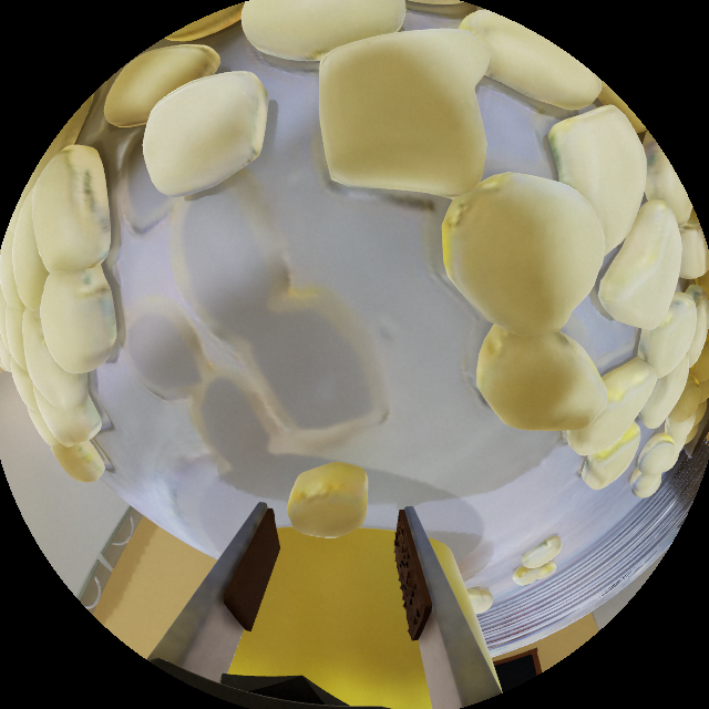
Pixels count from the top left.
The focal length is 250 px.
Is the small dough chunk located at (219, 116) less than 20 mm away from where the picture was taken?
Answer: No
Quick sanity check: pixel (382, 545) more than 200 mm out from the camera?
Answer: No
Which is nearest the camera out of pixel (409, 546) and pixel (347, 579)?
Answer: Pixel (409, 546)
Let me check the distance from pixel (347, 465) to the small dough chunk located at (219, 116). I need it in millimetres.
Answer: 119 mm
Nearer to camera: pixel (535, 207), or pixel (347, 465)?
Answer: Pixel (535, 207)
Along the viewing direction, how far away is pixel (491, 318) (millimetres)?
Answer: 62 mm
